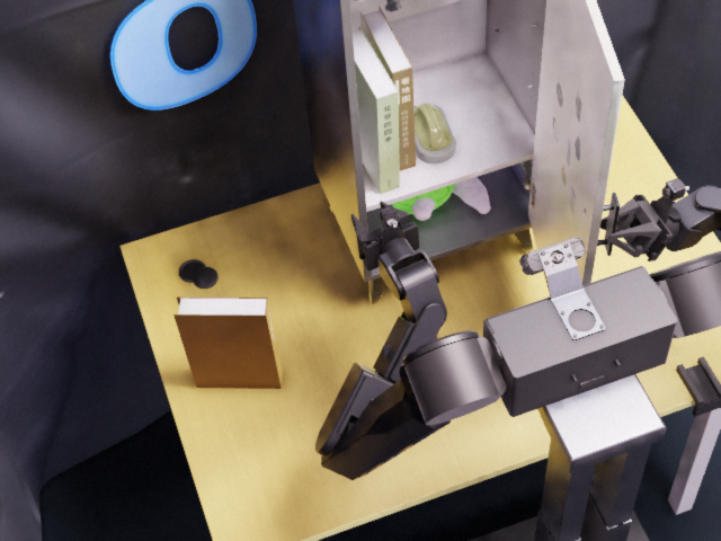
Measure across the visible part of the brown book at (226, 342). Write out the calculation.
Physical size: about 18.0 cm
Opposite edges: (182, 342), (277, 342)
Size in pixels = 277 - 182 = 95 px
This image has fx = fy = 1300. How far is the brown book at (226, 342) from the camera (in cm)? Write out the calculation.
Distance from the camera = focal length * physical size / size in pixels = 1300 * 18.0 / 95 = 246.3 cm
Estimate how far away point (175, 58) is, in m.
2.560
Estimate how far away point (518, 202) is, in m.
2.678
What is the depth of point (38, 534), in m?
3.241
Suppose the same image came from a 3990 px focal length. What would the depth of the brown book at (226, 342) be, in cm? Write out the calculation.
Distance from the camera = focal length * physical size / size in pixels = 3990 * 18.0 / 95 = 756.0 cm
